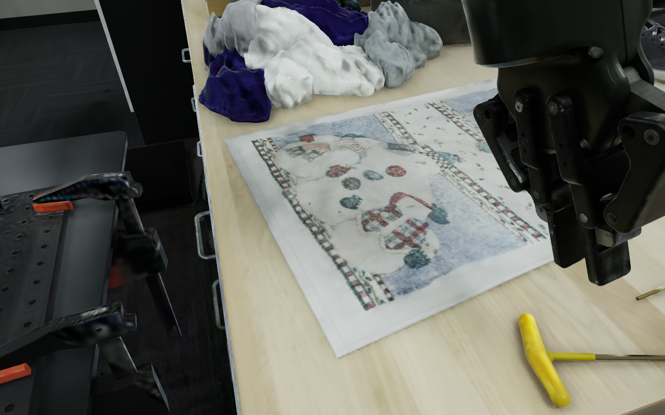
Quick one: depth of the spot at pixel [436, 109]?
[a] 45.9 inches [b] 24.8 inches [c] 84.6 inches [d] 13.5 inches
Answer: [b] 24.8 inches
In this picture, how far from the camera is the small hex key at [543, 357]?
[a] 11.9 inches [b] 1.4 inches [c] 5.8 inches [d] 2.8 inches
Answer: [a] 11.9 inches
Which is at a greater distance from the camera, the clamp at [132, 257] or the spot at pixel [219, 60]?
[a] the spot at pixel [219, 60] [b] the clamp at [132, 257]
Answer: [a] the spot at pixel [219, 60]
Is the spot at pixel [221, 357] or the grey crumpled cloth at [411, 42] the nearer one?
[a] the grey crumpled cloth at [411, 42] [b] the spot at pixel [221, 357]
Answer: [a] the grey crumpled cloth at [411, 42]
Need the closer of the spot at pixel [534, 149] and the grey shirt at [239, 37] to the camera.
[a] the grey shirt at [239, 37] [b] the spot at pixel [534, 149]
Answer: [b] the spot at pixel [534, 149]
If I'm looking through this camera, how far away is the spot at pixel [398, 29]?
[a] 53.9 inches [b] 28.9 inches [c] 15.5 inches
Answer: [b] 28.9 inches
